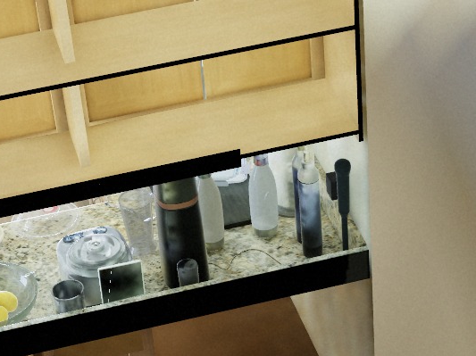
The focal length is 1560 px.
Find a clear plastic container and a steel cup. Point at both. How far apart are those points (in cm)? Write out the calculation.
Clear plastic container: at (141, 204), depth ~ 468.3 cm
Steel cup: at (66, 293), depth ~ 441.3 cm
Gap across the image ~ 32.1 cm
Depth gap = 468.3 - 441.3 = 27.0 cm
Straight-line distance = sqrt(gap across the image**2 + depth gap**2) = sqrt(32.1**2 + 27.0**2) = 41.9 cm
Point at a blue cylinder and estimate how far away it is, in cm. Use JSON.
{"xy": [310, 178], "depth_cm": 442.5}
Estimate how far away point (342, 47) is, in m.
4.192
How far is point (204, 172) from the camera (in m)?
4.163
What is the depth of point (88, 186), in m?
4.101
